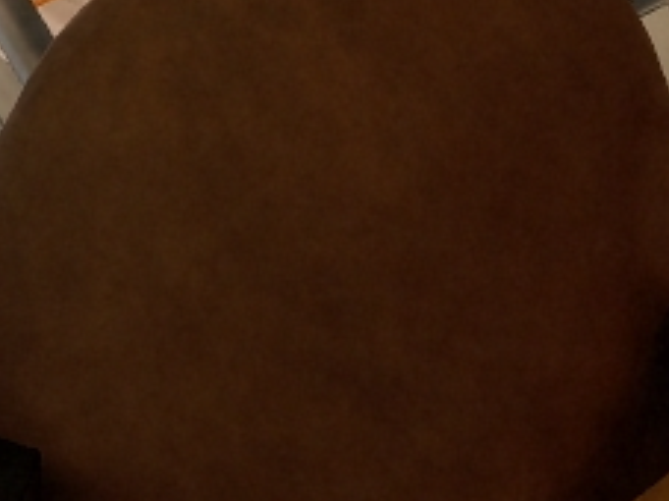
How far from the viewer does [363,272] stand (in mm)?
83

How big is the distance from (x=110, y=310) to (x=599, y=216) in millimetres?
26

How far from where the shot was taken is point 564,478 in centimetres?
9.1

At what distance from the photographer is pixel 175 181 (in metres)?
0.08

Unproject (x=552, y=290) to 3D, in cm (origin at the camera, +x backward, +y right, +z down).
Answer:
(-8.7, 1.1, 0.2)

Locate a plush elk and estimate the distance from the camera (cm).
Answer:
(251, 219), 8.3 cm

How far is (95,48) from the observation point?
0.09 metres

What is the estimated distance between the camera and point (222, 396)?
83 millimetres

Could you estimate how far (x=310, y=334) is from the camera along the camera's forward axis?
0.272 feet

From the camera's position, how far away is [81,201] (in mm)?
84

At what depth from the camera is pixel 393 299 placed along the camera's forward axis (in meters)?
0.08

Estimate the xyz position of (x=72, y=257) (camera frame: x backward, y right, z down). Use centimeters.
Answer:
(-8.4, -1.3, 0.0)

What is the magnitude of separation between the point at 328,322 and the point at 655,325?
0.02 metres

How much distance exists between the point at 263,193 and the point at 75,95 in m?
0.01
